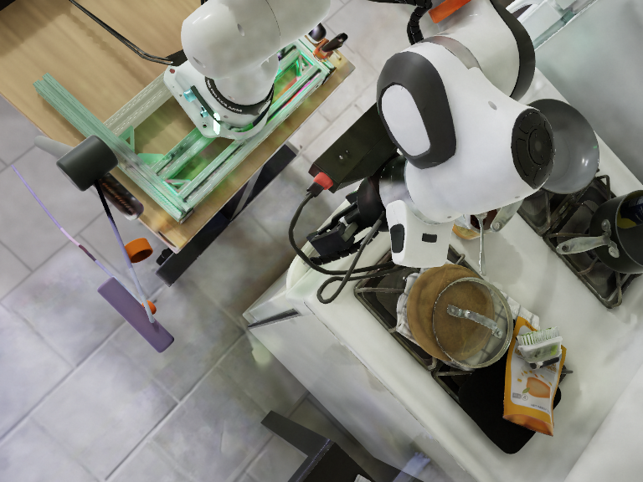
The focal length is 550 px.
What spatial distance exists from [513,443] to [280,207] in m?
1.192

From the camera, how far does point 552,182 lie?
1.153m

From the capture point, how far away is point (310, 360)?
55.62 inches

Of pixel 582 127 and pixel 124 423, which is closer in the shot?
pixel 582 127

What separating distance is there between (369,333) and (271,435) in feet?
3.140

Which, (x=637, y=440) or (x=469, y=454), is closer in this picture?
(x=637, y=440)

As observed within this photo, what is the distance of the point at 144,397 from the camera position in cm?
173.7

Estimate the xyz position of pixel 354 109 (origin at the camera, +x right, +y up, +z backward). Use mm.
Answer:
(128, 512, -2133)

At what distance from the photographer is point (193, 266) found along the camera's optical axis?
6.084ft

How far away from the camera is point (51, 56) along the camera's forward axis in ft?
3.731

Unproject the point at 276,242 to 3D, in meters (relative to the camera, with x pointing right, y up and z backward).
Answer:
(-0.159, -0.004, -1.948)

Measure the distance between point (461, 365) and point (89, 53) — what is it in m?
0.984

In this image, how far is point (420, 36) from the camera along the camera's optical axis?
1.900 feet

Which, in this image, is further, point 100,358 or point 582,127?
point 100,358

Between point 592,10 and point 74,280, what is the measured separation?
1588 mm

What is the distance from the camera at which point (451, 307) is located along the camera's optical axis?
3.302ft

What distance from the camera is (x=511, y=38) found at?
538 mm
